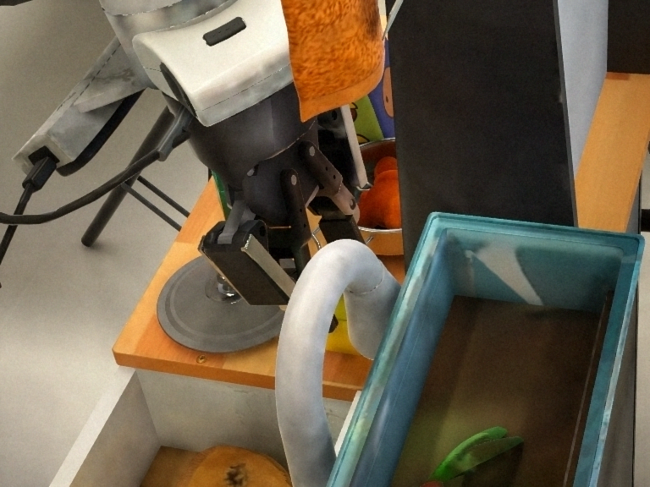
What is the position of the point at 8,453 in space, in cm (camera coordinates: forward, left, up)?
(159.4, 36.6, -24.3)

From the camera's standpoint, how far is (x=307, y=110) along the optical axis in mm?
509

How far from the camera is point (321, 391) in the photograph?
565 mm

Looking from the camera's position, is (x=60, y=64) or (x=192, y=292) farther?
(x=60, y=64)

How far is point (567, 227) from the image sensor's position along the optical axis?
0.639 meters

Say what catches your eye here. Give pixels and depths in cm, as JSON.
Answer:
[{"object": "toy", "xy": [472, 447], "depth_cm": 58.2}, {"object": "light stand", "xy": [111, 210], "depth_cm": 175.1}, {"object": "gray faucet spout", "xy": [305, 400], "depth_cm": 55.9}, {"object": "orange cloth", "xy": [327, 29], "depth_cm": 48.1}]

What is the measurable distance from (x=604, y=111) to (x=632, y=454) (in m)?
0.438

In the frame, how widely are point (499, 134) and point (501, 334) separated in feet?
0.311

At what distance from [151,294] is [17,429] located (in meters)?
0.782

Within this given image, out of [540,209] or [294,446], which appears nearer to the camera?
[294,446]

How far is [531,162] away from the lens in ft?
2.168

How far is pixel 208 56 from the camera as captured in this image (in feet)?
2.128

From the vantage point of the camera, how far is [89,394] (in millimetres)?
1649

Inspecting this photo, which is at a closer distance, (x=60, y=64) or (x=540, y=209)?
(x=540, y=209)

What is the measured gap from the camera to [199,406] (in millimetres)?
876

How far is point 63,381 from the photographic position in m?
1.671

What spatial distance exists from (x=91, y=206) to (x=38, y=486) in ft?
1.621

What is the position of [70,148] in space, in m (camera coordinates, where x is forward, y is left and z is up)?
(0.713, 0.131, 0.049)
